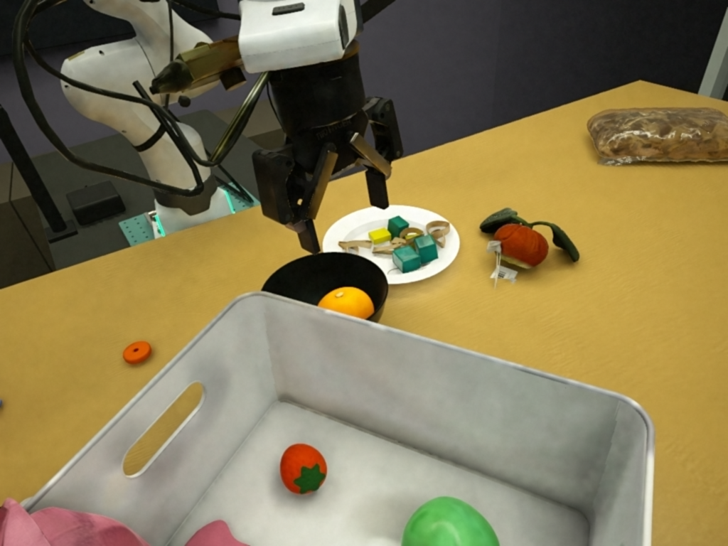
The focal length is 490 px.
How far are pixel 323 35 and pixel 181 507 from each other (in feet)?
1.435

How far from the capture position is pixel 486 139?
3.728ft

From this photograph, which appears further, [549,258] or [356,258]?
[549,258]

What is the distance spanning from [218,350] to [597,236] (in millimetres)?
633

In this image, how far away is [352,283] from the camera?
0.713 metres

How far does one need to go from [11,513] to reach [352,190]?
0.779m

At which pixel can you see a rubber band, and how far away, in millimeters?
(397,240), 803 millimeters

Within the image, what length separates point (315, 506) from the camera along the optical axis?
47.8cm

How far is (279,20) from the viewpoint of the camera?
0.987ft

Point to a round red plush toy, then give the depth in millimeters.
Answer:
(517,239), 705 millimeters

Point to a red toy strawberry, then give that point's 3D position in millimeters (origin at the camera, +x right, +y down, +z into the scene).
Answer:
[293,472], at (-67, 190, 463)

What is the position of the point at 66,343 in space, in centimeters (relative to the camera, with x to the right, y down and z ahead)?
(-42.9, 10.2, 70.0)

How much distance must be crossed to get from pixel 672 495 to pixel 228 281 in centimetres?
63.6

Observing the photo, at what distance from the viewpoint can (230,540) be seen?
0.454 metres

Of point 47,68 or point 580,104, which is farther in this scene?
point 580,104

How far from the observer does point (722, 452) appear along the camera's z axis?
49.1cm

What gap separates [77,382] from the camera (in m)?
0.639

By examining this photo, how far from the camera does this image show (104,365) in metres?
0.660

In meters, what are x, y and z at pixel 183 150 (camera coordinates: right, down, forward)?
(-0.144, -0.098, 0.386)
